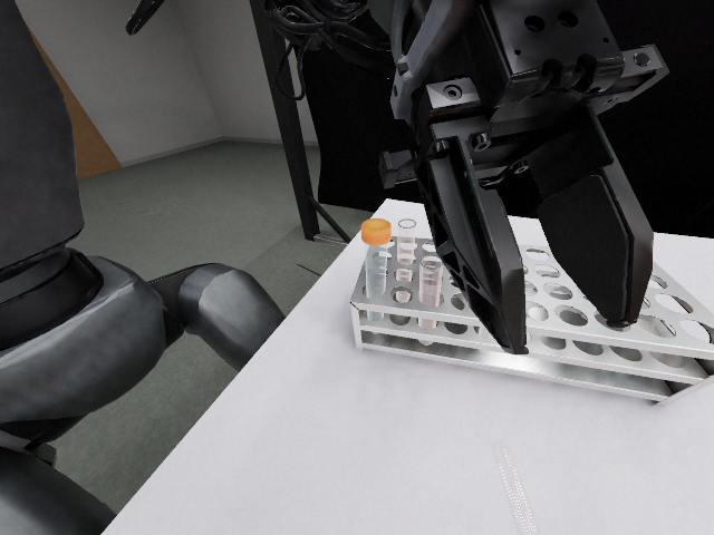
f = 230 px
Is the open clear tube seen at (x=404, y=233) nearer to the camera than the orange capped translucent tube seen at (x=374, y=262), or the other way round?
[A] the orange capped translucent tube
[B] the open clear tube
A
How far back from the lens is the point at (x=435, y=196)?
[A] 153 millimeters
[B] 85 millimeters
B
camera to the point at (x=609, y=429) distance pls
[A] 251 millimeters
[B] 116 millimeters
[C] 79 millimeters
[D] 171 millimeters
D
